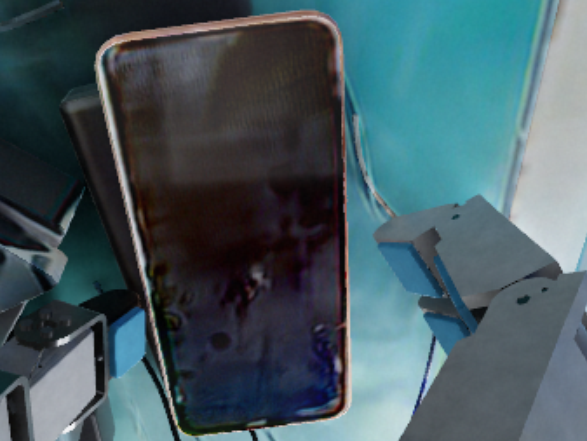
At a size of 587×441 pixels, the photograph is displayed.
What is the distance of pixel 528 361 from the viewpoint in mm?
105

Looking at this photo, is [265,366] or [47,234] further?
[265,366]

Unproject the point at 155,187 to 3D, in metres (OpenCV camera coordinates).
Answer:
(-0.046, -0.011, 0.180)

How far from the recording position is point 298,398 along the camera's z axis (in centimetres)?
22.6

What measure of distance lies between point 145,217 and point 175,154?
0.025 meters

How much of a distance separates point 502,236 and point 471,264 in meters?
0.012

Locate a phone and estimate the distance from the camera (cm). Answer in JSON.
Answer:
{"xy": [276, 335], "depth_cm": 21.2}

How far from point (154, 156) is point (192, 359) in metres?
0.084

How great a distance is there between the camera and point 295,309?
8.18 inches

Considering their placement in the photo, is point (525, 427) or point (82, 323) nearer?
point (525, 427)

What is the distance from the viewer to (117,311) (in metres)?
0.184

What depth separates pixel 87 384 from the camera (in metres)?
0.171

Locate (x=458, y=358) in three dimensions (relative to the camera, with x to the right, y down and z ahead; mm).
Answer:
(34, 29, 116)

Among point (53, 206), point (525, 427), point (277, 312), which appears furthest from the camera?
point (277, 312)

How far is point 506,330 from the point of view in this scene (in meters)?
0.116

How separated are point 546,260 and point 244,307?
10.8 cm

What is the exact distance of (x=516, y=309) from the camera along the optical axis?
0.393ft

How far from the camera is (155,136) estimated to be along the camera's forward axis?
0.570 ft
